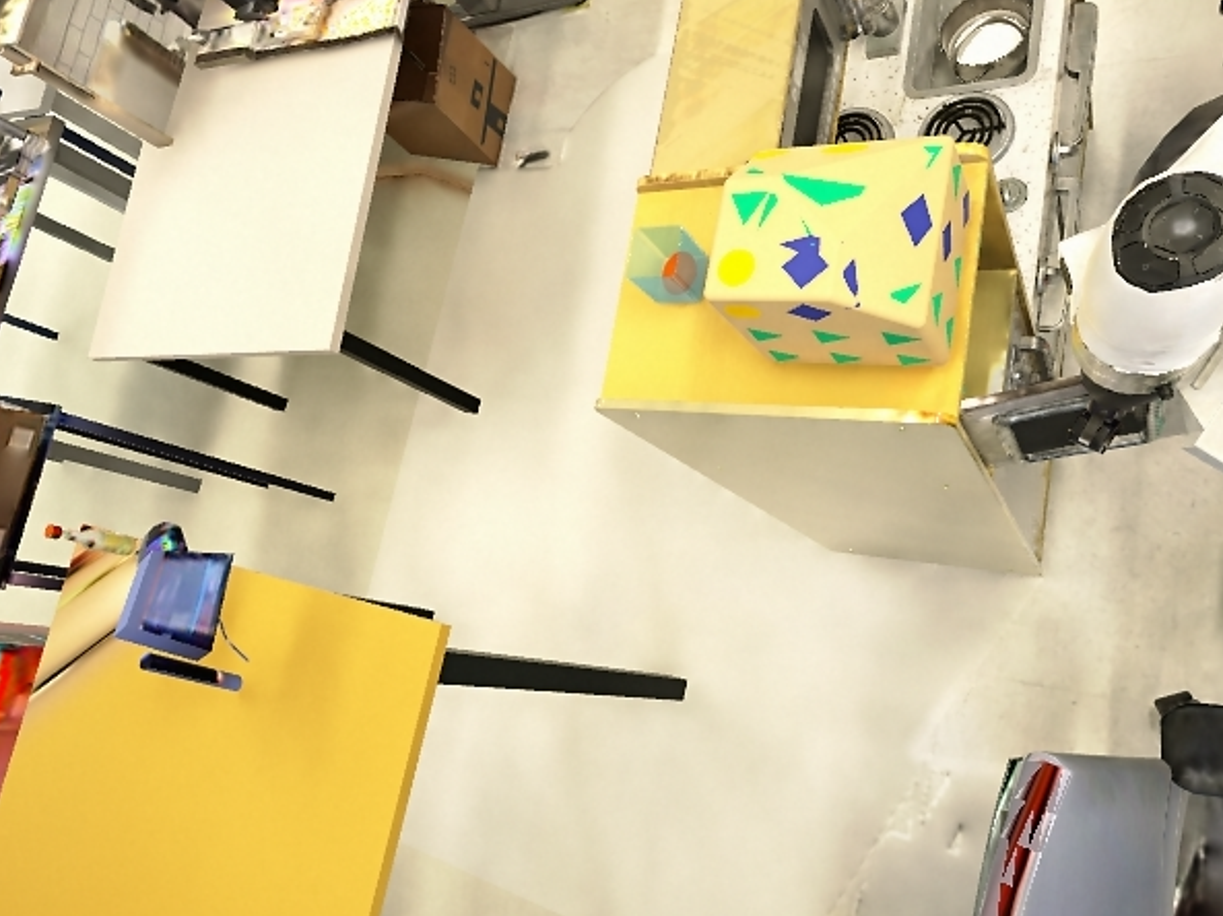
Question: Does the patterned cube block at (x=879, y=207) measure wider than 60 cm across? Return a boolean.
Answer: False

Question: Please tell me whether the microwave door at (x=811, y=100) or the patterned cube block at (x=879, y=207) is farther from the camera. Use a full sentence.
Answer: Between the microwave door at (x=811, y=100) and the patterned cube block at (x=879, y=207), the more distant from the lens is the microwave door.

